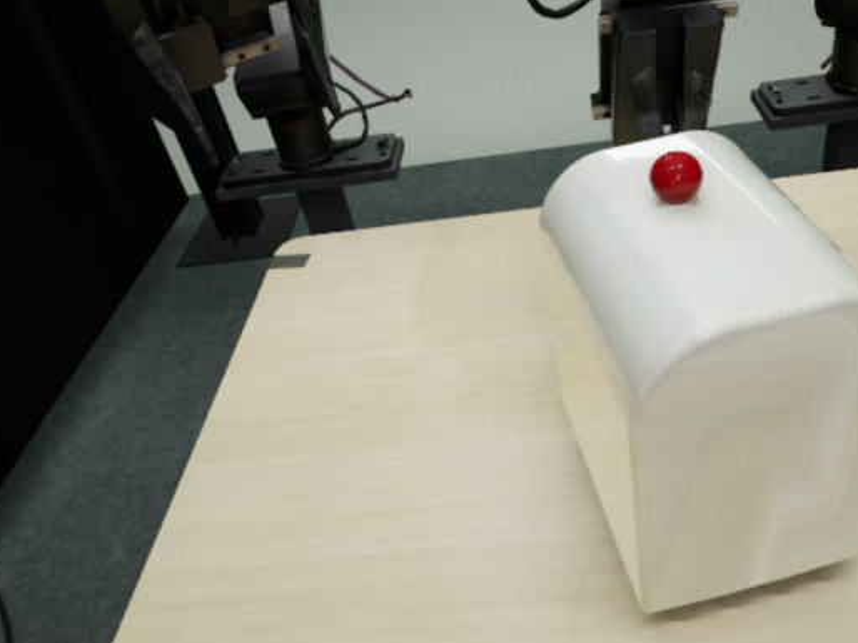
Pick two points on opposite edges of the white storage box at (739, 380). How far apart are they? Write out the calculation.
Actual span ≈ 23.7 cm
Endpoints: (671, 135), (794, 574)
Span in the image = √((794 - 671)² + (574 - 135)²) = 456 px
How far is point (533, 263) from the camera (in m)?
0.691
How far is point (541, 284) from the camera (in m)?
0.663
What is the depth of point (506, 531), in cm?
47.0
